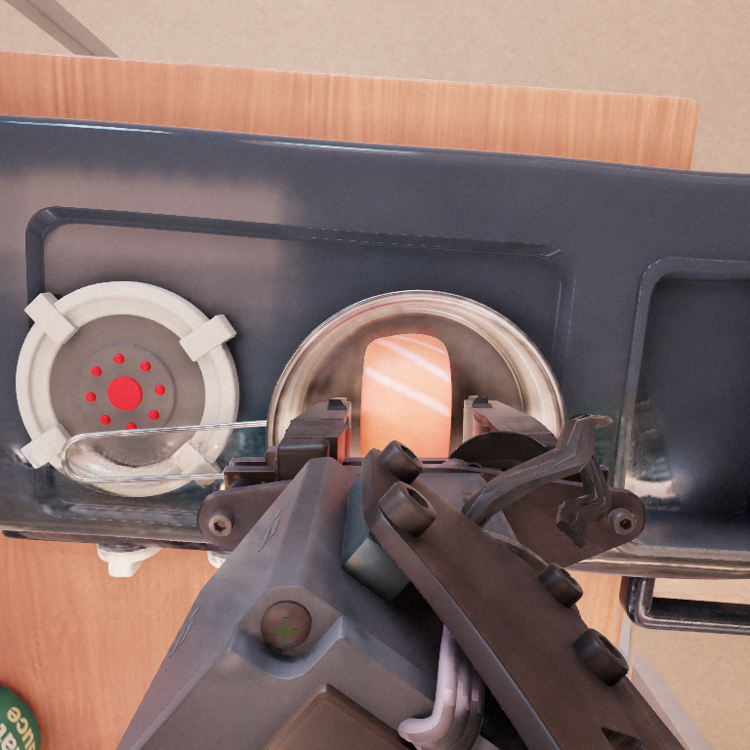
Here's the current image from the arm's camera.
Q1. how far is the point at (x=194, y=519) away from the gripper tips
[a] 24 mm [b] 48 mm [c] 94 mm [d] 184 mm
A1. c

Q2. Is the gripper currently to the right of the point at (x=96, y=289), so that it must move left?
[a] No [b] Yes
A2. b

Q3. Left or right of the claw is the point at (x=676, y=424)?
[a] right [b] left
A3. a

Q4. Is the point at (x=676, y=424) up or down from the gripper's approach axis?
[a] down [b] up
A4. a

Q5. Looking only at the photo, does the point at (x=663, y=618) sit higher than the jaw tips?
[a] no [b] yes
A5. a

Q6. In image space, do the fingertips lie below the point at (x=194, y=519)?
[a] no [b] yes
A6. a

